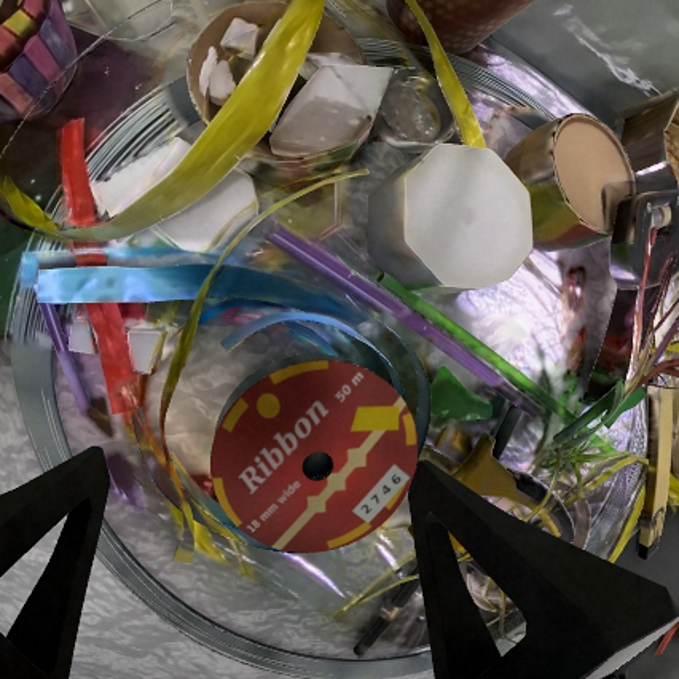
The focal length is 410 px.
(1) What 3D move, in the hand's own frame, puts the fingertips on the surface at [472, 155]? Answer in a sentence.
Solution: The hand-frame displacement from the fingertips to the surface at [472, 155] is 0.076 m right, 0.084 m up and 0.063 m forward.
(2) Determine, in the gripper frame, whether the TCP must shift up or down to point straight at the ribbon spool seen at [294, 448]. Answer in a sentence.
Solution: In the gripper frame, pointing straight at the ribbon spool seen at [294, 448] requires the gripper to move down.
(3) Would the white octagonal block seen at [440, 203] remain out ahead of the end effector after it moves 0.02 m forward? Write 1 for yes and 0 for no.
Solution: 1
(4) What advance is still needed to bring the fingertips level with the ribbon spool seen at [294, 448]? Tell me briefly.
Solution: 0.032 m forward.
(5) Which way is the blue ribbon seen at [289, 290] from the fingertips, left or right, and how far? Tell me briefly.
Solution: For the blue ribbon seen at [289, 290]: 0.010 m right.
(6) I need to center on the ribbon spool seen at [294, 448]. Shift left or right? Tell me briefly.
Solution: Right, I think.
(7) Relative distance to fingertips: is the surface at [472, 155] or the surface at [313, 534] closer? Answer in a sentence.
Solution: The closer one is the surface at [313, 534].
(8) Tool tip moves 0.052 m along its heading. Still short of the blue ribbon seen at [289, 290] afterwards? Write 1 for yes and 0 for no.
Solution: 1
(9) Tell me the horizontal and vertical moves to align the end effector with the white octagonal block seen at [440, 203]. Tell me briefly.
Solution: Roughly 0.062 m right and 0.066 m up.
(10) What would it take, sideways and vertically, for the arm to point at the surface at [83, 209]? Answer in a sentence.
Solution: I'd say 0.081 m left and 0.061 m up.
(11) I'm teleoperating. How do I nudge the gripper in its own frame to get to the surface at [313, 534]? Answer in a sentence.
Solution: The hand-frame displacement from the fingertips to the surface at [313, 534] is 0.019 m right, 0.053 m down and 0.020 m forward.
